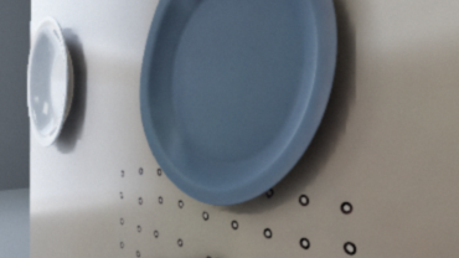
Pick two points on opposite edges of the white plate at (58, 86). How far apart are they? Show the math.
Real size ≈ 16.5 cm
Edge pixels: (50, 16), (50, 146)
Apparent size = 146 − 16 = 130 px
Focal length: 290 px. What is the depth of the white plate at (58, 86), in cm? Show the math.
Depth = focal length × real size / apparent size = 290 × 16.5 / 130 = 36.8 cm
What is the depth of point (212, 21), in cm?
20.1
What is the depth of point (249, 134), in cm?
18.1
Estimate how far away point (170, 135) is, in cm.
22.7
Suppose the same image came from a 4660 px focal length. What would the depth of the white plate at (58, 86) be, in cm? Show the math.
Depth = focal length × real size / apparent size = 4660 × 16.5 / 130 = 591.5 cm
